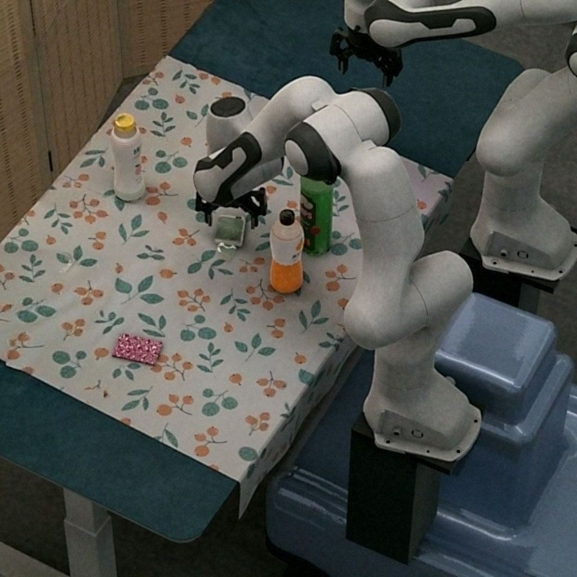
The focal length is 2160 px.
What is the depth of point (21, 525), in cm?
484.5
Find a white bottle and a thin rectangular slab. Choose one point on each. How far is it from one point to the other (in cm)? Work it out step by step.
White bottle: pixel (134, 189), depth ≈ 444.1 cm
Thin rectangular slab: pixel (148, 349), depth ≈ 420.8 cm
Difference in the image plane ≈ 32.6 cm
Depth difference = 444.1 − 420.8 = 23.3 cm
Straight-line distance = √(difference in the image plane² + depth difference²) = √(32.6² + 23.3²) = 40.1 cm
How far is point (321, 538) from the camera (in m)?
4.51
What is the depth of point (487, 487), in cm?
437.2
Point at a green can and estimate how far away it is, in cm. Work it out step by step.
Position in the image: (319, 215)
Opposite edges: (299, 220), (332, 221)
Apparent span = √((332 − 299)² + (221 − 220)²) = 33 px
True span ≈ 6.5 cm
Depth = focal length × true span ÷ apparent span = 2160 × 6.5 ÷ 33 = 425.5 cm
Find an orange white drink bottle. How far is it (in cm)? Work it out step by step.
Position in the image: (288, 260)
Opposite edges: (272, 255), (300, 255)
Apparent span = 300 − 272 = 28 px
True span ≈ 5.6 cm
Depth = focal length × true span ÷ apparent span = 2160 × 5.6 ÷ 28 = 432.0 cm
